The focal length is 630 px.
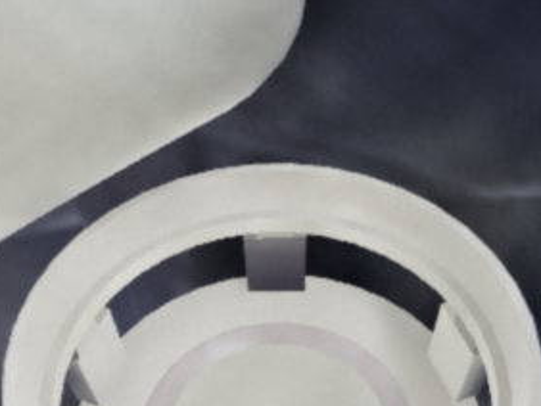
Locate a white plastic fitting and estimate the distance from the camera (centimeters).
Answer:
[409, 403], 11.5 centimeters

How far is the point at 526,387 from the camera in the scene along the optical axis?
0.084m

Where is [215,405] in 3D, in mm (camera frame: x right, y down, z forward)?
(-12, 45, 135)

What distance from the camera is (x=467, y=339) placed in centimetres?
10.8

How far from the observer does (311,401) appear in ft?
0.465

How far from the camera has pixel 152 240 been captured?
4.77 inches

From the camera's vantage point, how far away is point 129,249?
0.387ft

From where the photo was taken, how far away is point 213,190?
121 millimetres

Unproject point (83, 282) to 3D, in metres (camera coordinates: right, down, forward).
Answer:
(-0.034, 0.014, 0.110)

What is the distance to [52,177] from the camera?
8.3 centimetres

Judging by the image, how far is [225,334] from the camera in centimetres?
12.7

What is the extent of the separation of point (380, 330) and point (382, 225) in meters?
0.024
